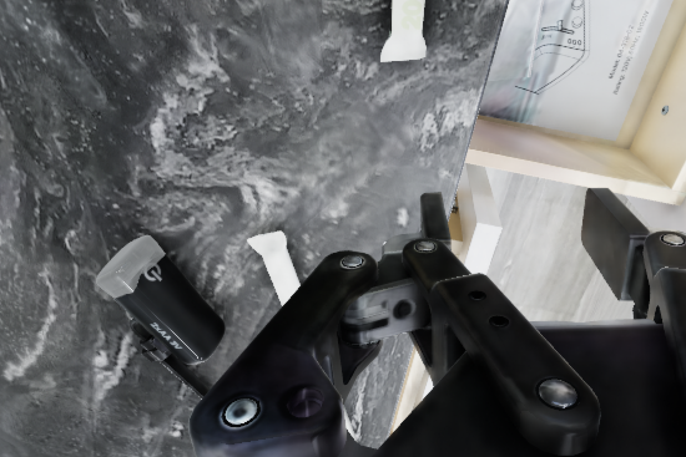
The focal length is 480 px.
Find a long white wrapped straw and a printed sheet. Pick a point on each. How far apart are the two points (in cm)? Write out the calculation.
Long white wrapped straw: at (278, 253), depth ≈ 28.4 cm
Printed sheet: at (595, 82), depth ≈ 38.8 cm
Offset across the image ≈ 26.4 cm
Depth offset = 38.8 - 28.4 = 10.4 cm
Distance = sqrt(offset across the image^2 + depth offset^2) = sqrt(26.4^2 + 10.4^2) = 28.4 cm
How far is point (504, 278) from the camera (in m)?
1.34
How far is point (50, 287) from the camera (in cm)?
32.0
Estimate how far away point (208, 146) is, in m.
0.27
